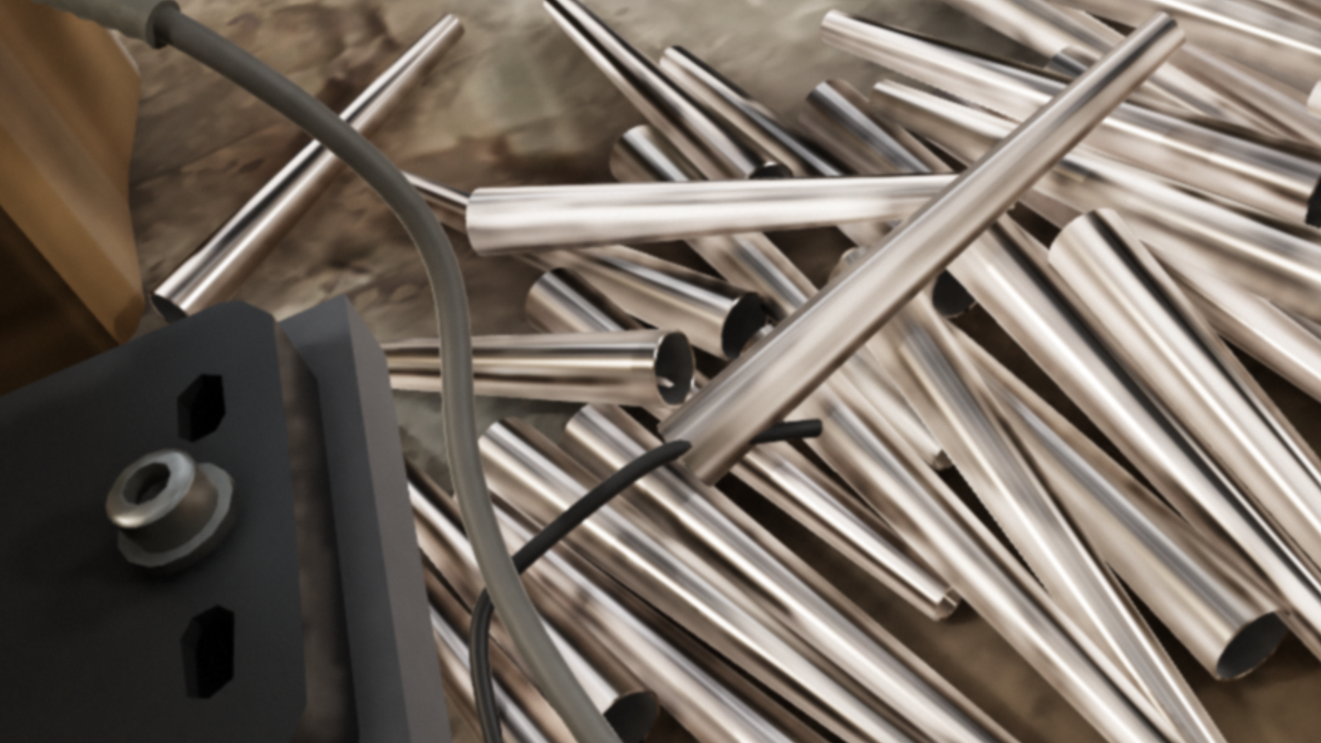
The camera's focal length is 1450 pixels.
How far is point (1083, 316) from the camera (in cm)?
34.2
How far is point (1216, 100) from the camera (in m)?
0.398
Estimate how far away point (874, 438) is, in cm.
35.0
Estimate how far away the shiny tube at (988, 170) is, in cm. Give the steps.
Physical size ≈ 15.7 cm
Edge pixels: (680, 459), (1159, 11)
Size in the image = sqrt((1159 - 680)^2 + (459 - 11)^2) = 656 px
Depth = focal length * physical size / size in the image = 1450 * 15.7 / 656 = 34.7 cm
